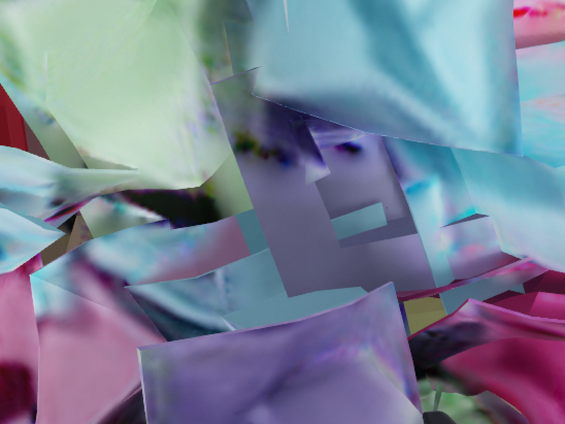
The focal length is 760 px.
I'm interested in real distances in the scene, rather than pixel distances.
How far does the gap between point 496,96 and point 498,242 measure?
3.4cm

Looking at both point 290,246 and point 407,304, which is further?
point 407,304

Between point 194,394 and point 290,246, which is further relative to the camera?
point 290,246

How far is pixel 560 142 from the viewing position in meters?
0.12

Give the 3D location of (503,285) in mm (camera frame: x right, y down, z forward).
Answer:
(42, 14, 145)

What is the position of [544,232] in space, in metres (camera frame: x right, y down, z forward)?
(0.043, 0.003, 0.125)

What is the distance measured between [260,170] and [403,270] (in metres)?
0.03

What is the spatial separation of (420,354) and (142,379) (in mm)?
87

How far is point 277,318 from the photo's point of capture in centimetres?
13.8

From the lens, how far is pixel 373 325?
112 millimetres

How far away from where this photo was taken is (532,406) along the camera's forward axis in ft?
0.51

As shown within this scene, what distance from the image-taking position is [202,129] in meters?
0.13

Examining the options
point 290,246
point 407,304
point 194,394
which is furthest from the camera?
point 407,304

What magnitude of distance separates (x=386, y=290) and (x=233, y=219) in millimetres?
51

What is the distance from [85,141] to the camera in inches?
5.27

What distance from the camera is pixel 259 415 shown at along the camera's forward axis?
0.10 metres

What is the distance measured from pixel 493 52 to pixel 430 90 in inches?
0.44

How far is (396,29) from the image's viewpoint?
11.6 cm

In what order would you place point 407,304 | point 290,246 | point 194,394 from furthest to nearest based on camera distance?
point 407,304
point 290,246
point 194,394

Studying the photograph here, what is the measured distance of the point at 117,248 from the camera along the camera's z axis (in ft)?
0.44

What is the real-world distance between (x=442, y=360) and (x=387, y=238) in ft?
0.12

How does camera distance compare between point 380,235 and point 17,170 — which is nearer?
point 17,170

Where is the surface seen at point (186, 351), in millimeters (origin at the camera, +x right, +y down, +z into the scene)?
(-11, 15, 85)
